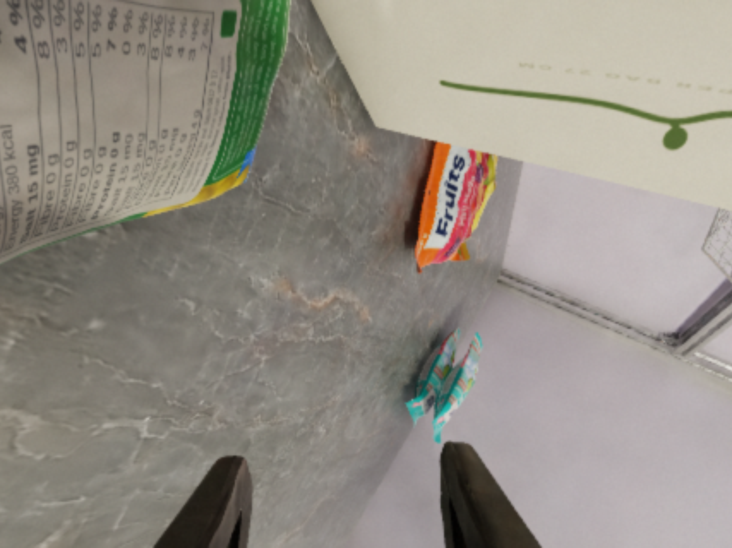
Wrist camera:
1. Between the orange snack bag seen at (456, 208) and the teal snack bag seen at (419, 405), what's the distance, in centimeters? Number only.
35.5
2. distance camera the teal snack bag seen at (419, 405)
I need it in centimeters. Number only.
63.9
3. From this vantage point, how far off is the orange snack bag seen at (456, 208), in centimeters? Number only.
39.3
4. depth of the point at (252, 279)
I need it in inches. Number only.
9.2
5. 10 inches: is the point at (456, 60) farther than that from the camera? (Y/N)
N
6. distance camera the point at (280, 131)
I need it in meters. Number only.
0.206
